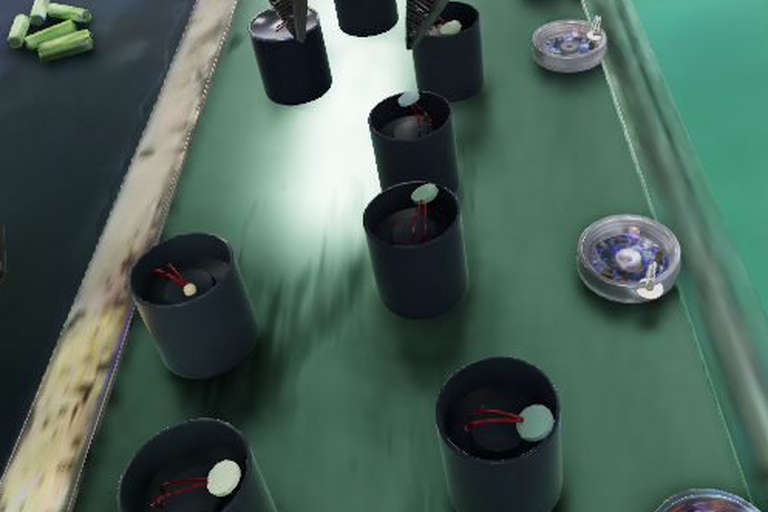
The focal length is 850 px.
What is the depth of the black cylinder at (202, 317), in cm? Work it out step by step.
True size ≈ 9.1 cm
Endpoints: (165, 239), (228, 369)
Apparent size = √((228 - 165)² + (369 - 239)²) = 144 px
Distance from the camera = focal length × true size / apparent size = 850 × 9.1 / 144 = 53.7 cm
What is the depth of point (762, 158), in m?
0.66
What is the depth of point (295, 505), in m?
0.46
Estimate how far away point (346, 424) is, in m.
0.50
